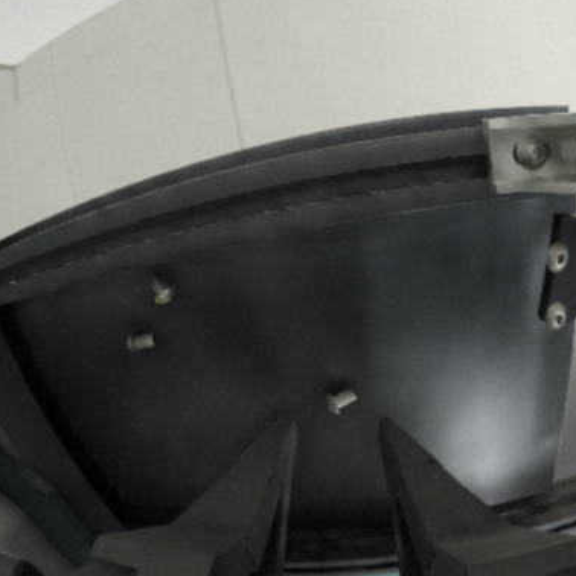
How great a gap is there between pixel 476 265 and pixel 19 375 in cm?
19.2

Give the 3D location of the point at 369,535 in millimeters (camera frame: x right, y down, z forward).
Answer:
(35, 120, 156)

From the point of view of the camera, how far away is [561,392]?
122mm

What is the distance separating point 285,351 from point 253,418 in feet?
0.115

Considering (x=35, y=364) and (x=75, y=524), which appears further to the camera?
(x=35, y=364)

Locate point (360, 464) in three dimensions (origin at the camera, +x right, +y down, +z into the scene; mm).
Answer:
(29, 74, 148)

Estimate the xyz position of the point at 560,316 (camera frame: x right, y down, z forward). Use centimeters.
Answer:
(9.0, 0.9, 10.5)

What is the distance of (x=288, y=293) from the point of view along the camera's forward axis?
12.6 cm

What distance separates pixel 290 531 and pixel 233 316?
12.4cm

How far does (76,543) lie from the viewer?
142 mm

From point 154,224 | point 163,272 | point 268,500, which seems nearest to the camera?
point 268,500

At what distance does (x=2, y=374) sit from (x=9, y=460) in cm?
3.9

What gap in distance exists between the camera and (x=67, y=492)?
14.9cm

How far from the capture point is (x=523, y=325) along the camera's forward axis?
115 mm

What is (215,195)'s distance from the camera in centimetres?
9.7

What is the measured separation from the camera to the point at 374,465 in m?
0.147

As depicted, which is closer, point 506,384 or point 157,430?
point 506,384

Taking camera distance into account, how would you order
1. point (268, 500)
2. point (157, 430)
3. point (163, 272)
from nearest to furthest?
point (268, 500) < point (163, 272) < point (157, 430)

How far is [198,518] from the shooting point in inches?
3.01

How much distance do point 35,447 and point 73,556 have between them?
0.072 meters

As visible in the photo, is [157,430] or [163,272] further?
[157,430]

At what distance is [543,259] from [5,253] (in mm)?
190

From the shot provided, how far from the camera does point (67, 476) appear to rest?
15.3cm
